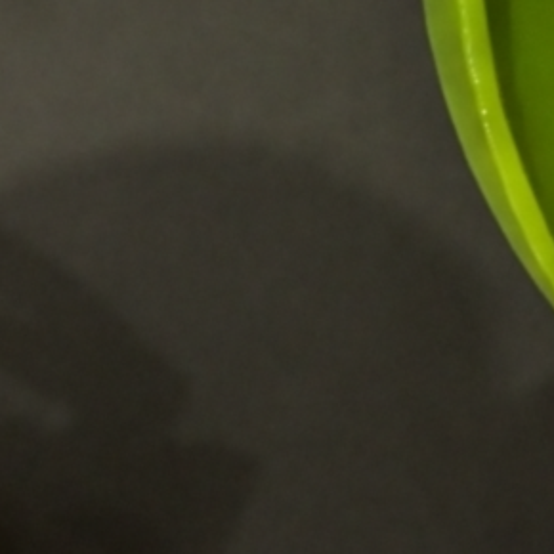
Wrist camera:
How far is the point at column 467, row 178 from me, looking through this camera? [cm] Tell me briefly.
26.6 centimetres, roughly.
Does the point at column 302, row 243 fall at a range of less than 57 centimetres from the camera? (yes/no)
Yes.
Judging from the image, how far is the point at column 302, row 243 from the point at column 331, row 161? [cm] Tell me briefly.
approx 1.7 centimetres
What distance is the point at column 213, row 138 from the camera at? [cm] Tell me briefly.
Approximately 25.8 centimetres.
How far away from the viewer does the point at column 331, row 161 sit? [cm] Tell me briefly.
Roughly 26.2 centimetres from the viewpoint.
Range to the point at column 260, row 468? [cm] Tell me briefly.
It's about 27.7 centimetres away.
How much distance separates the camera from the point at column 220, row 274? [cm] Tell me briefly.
Close to 26.5 centimetres.
